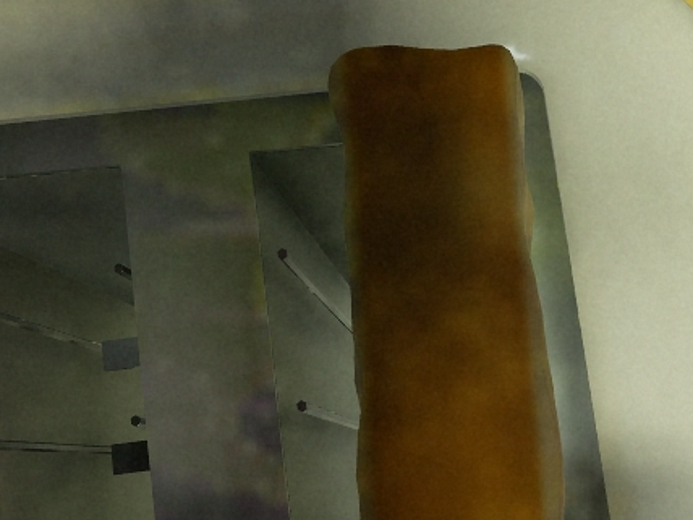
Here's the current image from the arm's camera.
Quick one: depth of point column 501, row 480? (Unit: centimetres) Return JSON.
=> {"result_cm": 9.9}
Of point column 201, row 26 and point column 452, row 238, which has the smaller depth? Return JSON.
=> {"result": "point column 452, row 238"}
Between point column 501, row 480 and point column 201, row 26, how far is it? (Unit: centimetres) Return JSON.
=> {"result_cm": 6.6}
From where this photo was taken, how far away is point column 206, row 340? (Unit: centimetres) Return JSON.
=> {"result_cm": 13.7}
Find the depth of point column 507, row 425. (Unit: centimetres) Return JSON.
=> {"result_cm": 10.0}
